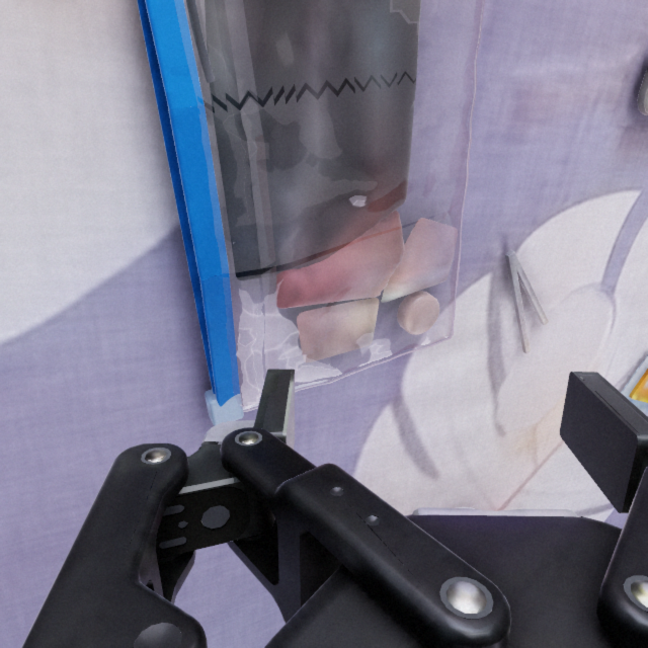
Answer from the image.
**Up or down in my own frame, to aim at the metal tweezers at x=512, y=257?**
Up

**Looking at the gripper, is the metal tweezers at x=512, y=257 off to its left or its right?**
Right

**The clear zippered pouch at x=324, y=195, left or right of the fingertips, and how much (cm)?**
Left by 3.2 cm

**displacement to point x=554, y=149, fingertip origin, gripper axes
Report lengths in cm.**
Right by 7.6 cm, up by 6.8 cm, forward by 10.8 cm

